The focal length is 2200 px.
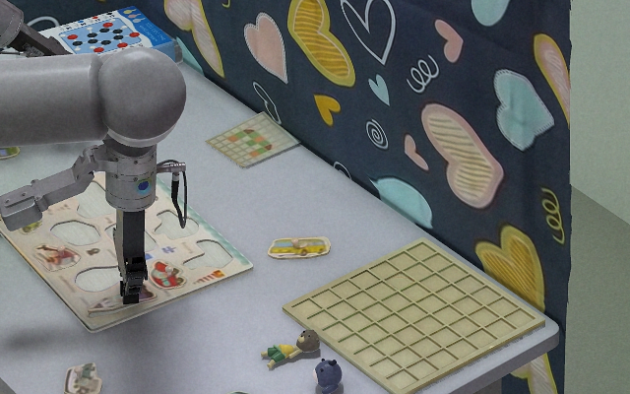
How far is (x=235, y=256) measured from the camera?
2641mm

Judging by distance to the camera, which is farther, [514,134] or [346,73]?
[346,73]

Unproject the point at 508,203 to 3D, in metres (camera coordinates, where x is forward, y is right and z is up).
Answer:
(2.501, 0.220, -0.007)

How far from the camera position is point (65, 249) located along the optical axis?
8.750 ft

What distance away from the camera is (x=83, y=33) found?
9.987ft

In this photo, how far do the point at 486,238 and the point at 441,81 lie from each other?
19.9 centimetres

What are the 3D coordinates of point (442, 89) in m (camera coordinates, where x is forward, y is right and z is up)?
(2.503, 0.145, 0.123)

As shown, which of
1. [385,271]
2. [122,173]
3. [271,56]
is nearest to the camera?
[122,173]

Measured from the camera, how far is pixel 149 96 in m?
2.055

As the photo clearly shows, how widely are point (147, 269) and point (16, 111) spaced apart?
0.479 meters

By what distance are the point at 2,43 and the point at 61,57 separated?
69.2 centimetres

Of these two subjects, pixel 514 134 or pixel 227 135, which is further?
pixel 227 135

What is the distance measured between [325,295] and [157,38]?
1.989 feet

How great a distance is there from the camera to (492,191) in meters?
2.513

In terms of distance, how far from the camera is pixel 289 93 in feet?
9.142

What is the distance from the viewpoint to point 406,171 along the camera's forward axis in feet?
8.685

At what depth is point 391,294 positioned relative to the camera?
2565 mm
